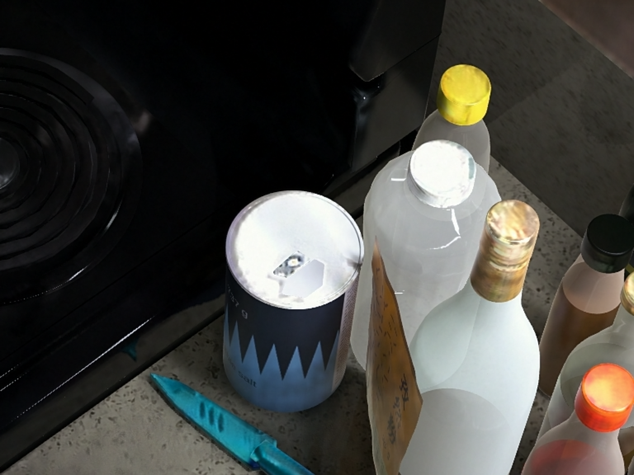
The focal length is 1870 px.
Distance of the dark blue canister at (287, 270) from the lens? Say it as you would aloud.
one hundred fifteen centimetres
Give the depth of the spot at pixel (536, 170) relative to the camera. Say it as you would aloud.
one hundred thirty-five centimetres
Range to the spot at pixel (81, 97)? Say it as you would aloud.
one hundred thirty-three centimetres
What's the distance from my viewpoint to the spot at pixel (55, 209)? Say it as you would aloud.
one hundred twenty-seven centimetres
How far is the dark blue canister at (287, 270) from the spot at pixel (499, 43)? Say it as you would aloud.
twenty-five centimetres
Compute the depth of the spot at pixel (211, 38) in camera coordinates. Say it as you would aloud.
one hundred thirty-four centimetres
